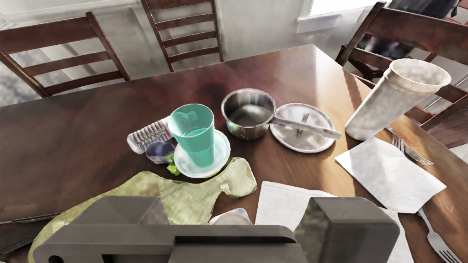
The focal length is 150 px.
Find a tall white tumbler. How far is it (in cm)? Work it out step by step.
Pixel: (399, 92)
Endpoints: (380, 79), (404, 113)
Apparent span = √((404 - 380)² + (113 - 79)²) = 42 px
Real span ≈ 9.0 cm
Distance from the camera = focal length · real span / apparent span = 150 · 9.0 / 42 = 32.1 cm
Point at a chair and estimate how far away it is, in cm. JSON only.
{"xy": [147, 9], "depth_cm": 85.6}
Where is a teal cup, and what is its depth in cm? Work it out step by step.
Pixel: (185, 127)
Endpoints: (180, 106), (215, 156)
Apparent span = √((215 - 180)² + (156 - 106)²) = 61 px
Real span ≈ 14.6 cm
Distance from the camera = focal length · real span / apparent span = 150 · 14.6 / 61 = 35.9 cm
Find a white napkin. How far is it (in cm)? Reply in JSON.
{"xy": [392, 167], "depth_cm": 37.6}
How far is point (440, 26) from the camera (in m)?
0.47
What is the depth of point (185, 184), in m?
0.36
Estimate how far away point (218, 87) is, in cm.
60.9
